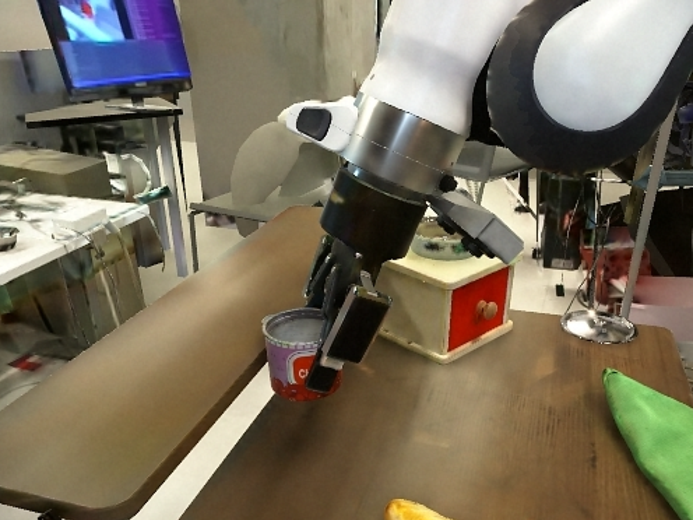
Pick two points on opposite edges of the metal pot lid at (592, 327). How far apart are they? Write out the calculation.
Actual size ≈ 9.8 cm
Edge pixels: (563, 327), (636, 327)
Size in the image = 636 - 563 = 73 px
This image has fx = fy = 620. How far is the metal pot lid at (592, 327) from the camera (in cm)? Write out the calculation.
Depth = focal length * actual size / size in the image = 620 * 9.8 / 73 = 83.2 cm
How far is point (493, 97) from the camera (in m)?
0.35
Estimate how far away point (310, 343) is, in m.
0.49
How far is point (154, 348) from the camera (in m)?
0.53
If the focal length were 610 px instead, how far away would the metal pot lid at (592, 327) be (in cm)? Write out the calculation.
Depth = focal length * actual size / size in the image = 610 * 9.8 / 73 = 81.9 cm
